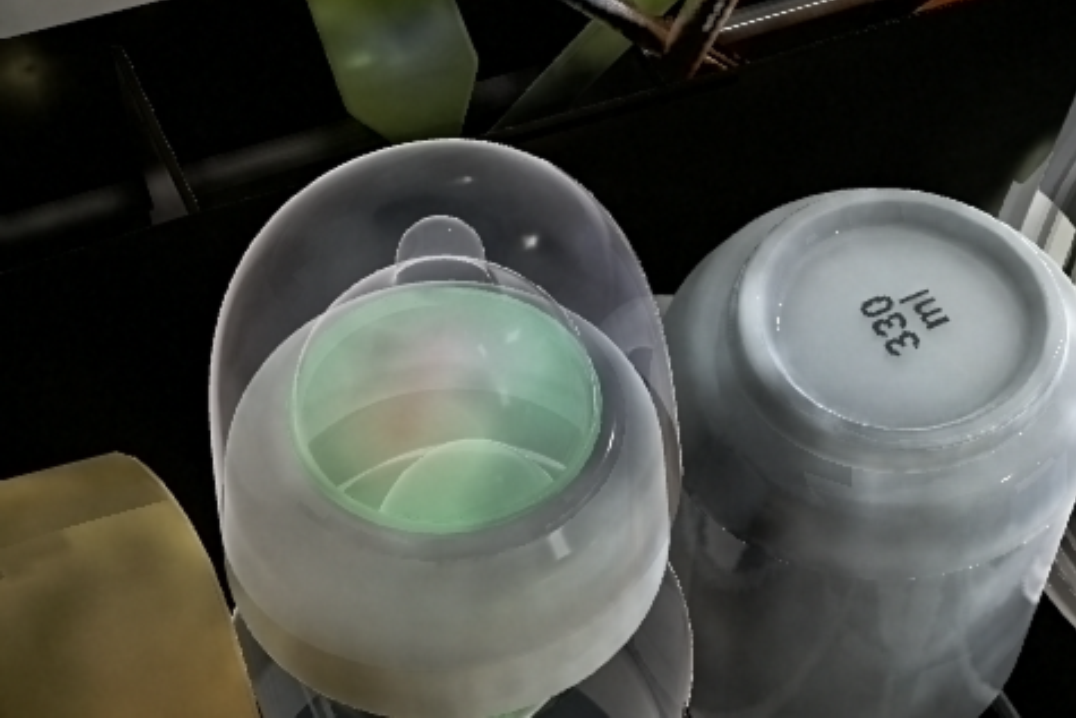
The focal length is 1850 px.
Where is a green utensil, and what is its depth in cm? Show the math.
Pixel: (399, 87)
Edges: (326, 54), (457, 5)
Apparent span = sqrt((457 - 326)^2 + (54 - 5)^2) = 140 px
Physical span ≈ 2.5 cm
Depth = focal length * physical span / apparent span = 1850 * 2.5 / 140 = 33.0 cm
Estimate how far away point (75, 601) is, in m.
0.191
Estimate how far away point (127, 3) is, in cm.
56.2
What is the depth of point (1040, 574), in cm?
33.4
